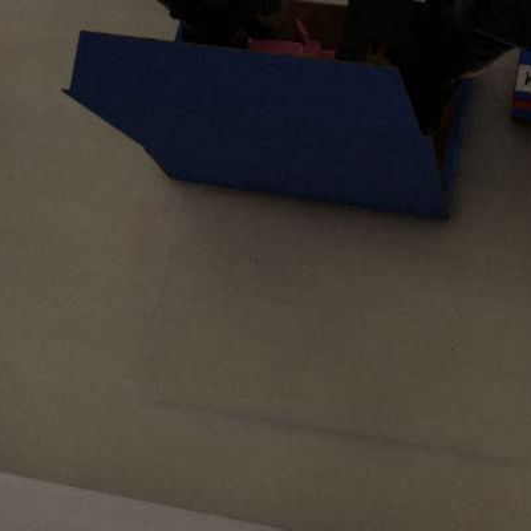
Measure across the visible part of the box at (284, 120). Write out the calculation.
Real size: about 35.3 cm
Opposite edges: (71, 80), (459, 154)
Apparent size = sqrt((459 - 71)^2 + (154 - 80)^2) = 395 px
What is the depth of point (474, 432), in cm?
80.8
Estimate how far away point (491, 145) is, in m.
0.884
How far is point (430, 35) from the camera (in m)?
0.698
